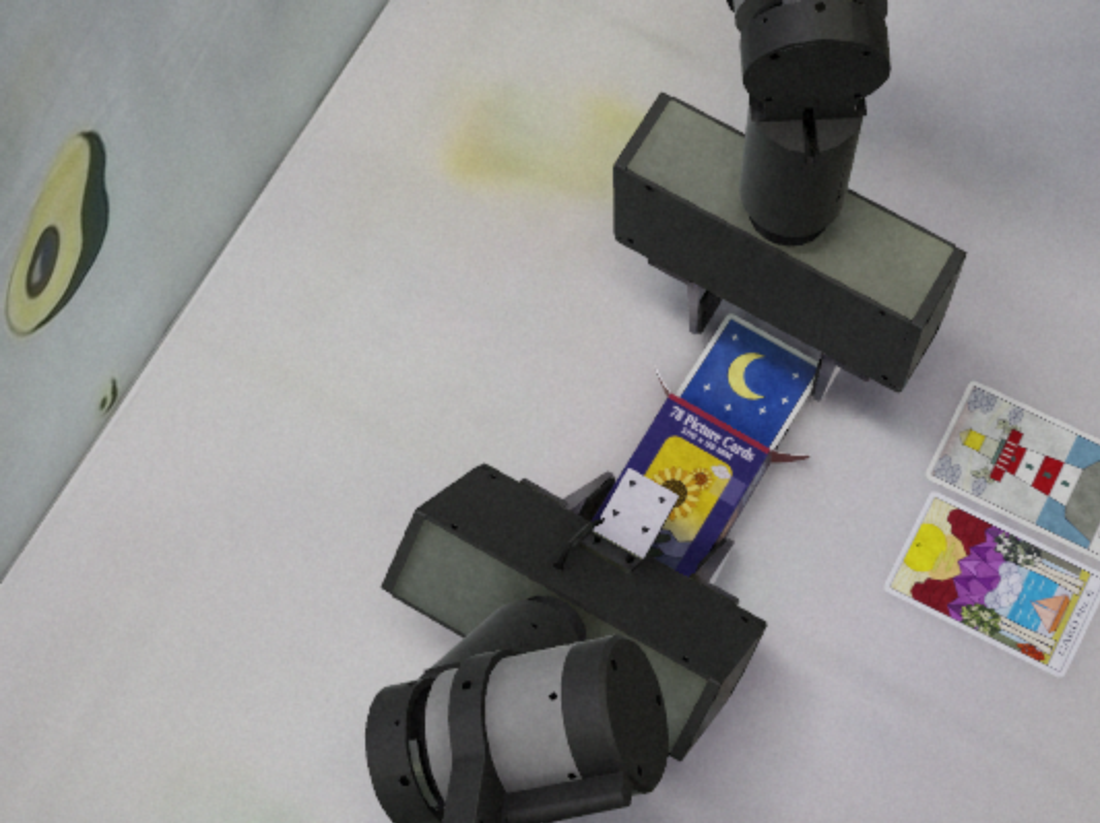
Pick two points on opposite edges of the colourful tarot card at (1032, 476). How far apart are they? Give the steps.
Actual size ≈ 5.8 cm
Edge pixels: (1013, 519), (1060, 420)
Size in the image = √((1060 - 1013)² + (519 - 420)²) = 110 px
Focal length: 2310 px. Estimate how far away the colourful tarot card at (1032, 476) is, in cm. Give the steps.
Distance from the camera = focal length · actual size / size in the image = 2310 · 5.8 / 110 = 121.8 cm
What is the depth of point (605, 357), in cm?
121.5
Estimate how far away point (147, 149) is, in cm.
110.0
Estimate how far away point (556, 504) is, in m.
1.091
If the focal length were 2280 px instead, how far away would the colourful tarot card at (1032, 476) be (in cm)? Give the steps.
Distance from the camera = focal length · actual size / size in the image = 2280 · 5.8 / 110 = 120.2 cm
